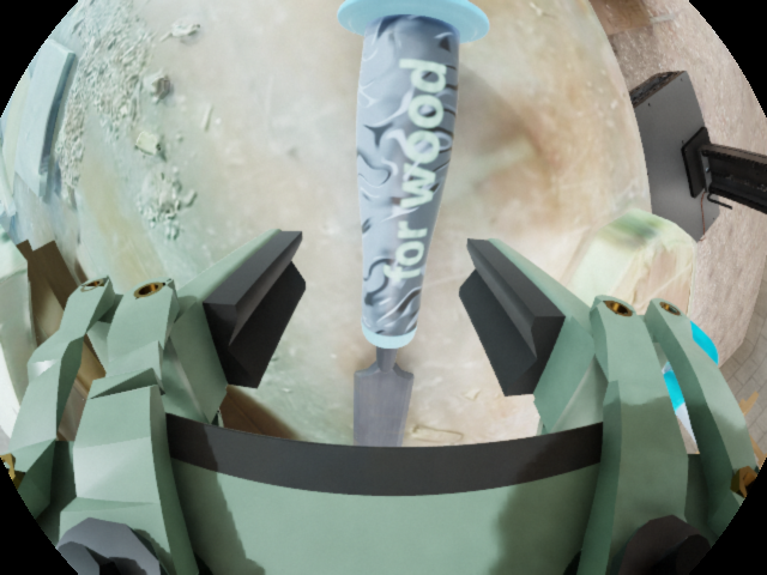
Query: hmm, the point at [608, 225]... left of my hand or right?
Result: right
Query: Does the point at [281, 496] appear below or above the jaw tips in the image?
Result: below
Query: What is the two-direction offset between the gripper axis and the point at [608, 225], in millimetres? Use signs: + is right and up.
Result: [123, 12]
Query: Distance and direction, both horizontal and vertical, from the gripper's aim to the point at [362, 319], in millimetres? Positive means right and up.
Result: [-9, -33]
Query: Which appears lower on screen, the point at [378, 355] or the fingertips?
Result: the point at [378, 355]
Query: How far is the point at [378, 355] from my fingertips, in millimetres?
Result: 58
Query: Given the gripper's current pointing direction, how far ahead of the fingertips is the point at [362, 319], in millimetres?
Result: 13
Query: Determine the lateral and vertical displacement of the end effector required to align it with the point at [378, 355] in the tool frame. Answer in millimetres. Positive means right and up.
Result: [-3, -56]
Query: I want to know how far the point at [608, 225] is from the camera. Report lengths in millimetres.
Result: 122
